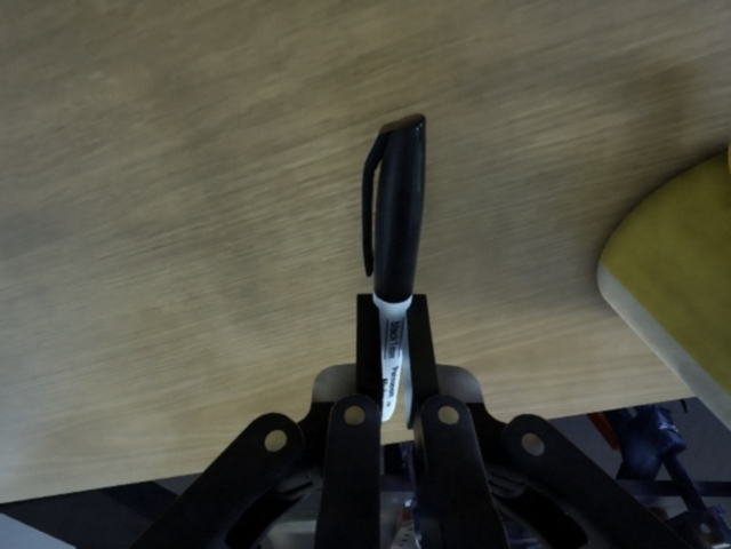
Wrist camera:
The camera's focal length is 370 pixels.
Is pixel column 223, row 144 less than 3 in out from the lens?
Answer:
No
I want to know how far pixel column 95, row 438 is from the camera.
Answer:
The camera sees pixel column 95, row 438 at a depth of 310 mm.
